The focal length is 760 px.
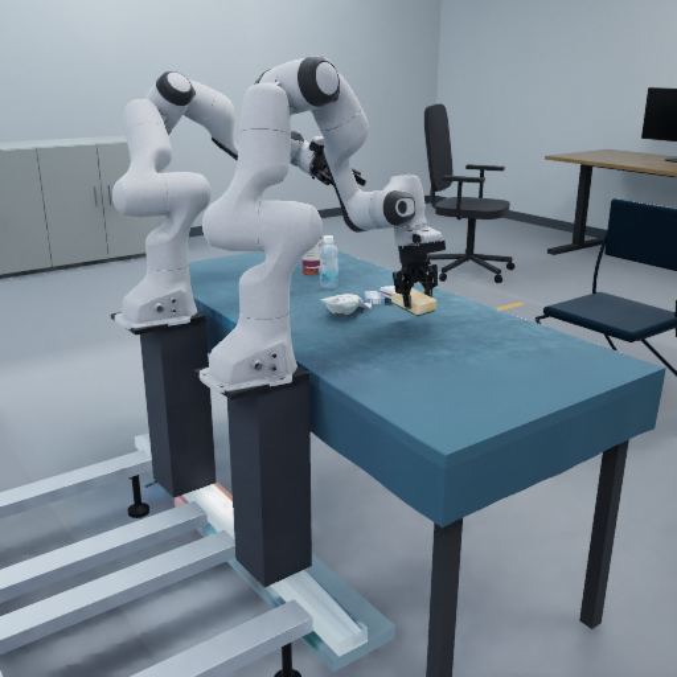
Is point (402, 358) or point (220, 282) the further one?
point (220, 282)

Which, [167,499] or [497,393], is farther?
[167,499]

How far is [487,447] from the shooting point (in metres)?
1.450

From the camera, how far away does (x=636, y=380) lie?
1.711m

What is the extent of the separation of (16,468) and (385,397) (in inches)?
68.98

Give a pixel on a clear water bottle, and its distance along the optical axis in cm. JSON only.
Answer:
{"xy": [329, 282], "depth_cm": 235.7}

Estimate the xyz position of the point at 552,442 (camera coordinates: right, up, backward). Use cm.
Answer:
(44.4, -21.6, -157.9)

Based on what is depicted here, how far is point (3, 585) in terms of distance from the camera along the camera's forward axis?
1853 millimetres

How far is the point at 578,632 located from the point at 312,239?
1.252 m

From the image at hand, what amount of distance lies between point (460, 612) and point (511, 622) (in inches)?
5.24

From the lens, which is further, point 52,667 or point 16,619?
point 52,667

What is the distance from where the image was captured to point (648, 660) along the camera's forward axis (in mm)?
1893

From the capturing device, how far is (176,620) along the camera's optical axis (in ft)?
6.640

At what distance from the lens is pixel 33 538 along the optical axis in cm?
236.7

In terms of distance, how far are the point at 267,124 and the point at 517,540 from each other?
4.937ft

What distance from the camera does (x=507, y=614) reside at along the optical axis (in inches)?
80.70

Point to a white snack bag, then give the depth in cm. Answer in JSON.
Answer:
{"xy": [343, 304], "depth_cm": 204.1}

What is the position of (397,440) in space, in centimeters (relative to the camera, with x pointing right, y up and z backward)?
(11.6, -20.3, -150.1)

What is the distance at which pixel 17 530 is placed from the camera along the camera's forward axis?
240.6cm
